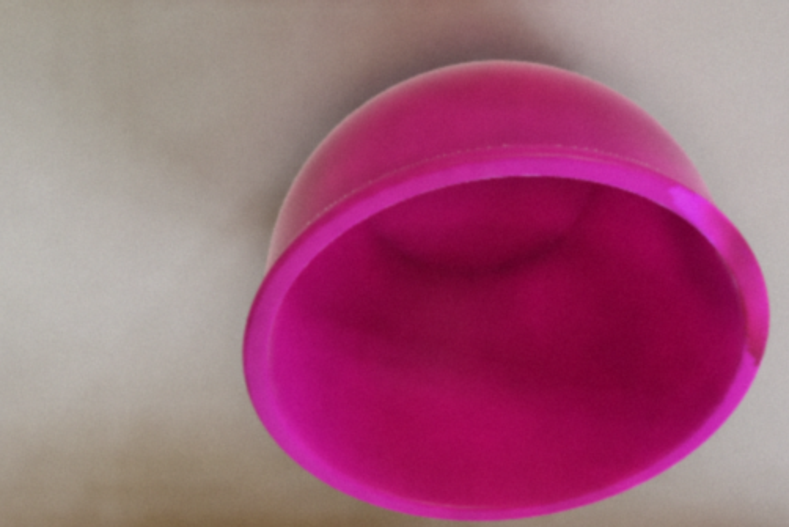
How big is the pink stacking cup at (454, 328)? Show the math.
True span ≈ 5.8 cm
Opposite edges: (280, 448), (694, 164)
Span in the image = √((694 − 280)² + (448 − 164)²) = 502 px
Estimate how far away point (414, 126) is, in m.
0.15
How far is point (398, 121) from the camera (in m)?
0.15
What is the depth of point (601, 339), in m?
0.19
